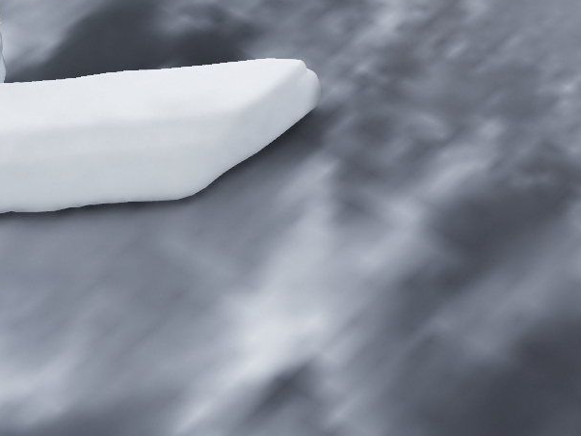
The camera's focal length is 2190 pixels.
Q: What's the distance to the off-white elongated block located at x=51, y=125 from the camera position, in centimeters? A rough figure will do.
A: Roughly 74 cm.
Q: Report the point-to-point distance between the off-white elongated block located at x=51, y=125 and the surface at x=143, y=195. (Unit: centimeters) A rough figure will do.
A: 4 cm or so.
Q: Distance from the surface at x=190, y=137 to the surface at x=147, y=93, in centimeters? A rough figure will do.
A: I'd say 2 cm.
Q: Give me the direct distance from the surface at x=83, y=189 to the surface at x=277, y=105. (Unit: centimeters) A rough figure will do.
A: Looks like 8 cm.
